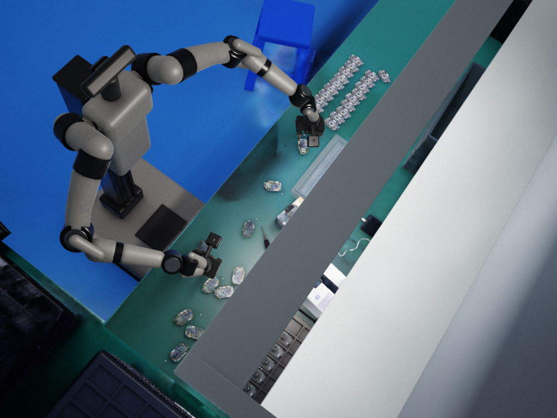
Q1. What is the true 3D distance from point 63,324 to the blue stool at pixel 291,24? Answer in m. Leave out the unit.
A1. 1.82

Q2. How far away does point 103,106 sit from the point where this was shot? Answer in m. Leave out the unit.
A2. 1.52

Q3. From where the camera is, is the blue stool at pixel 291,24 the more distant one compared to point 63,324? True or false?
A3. True

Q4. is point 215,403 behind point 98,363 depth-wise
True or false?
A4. False

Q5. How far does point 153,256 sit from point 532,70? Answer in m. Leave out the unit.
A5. 1.35

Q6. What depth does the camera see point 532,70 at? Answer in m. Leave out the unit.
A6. 1.75

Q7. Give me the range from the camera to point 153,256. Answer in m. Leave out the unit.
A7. 1.59

